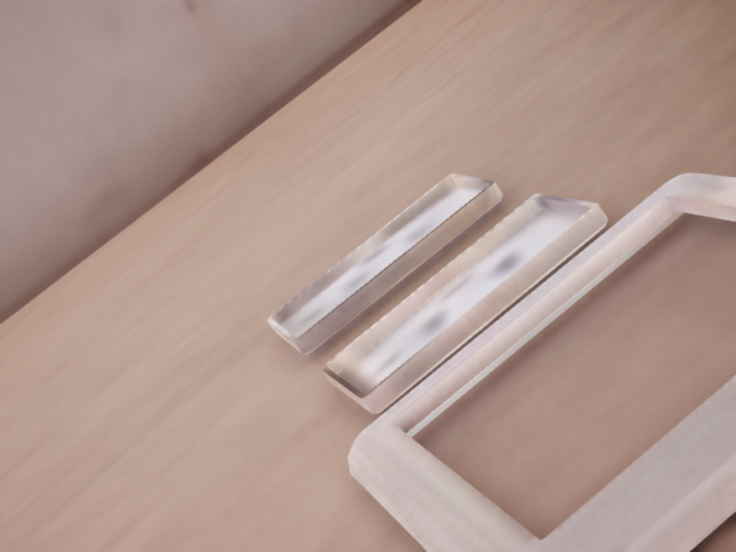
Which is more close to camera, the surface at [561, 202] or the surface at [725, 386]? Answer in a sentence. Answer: Pretty sure it's the surface at [725, 386].
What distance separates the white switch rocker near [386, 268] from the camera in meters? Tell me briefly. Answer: Depth: 0.325 m.
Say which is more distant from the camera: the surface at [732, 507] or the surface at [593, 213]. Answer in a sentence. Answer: It would be the surface at [593, 213].
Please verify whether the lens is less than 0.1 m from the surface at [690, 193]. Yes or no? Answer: No.
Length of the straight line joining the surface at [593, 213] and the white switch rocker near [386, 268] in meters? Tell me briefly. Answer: About 0.066 m, straight-line.
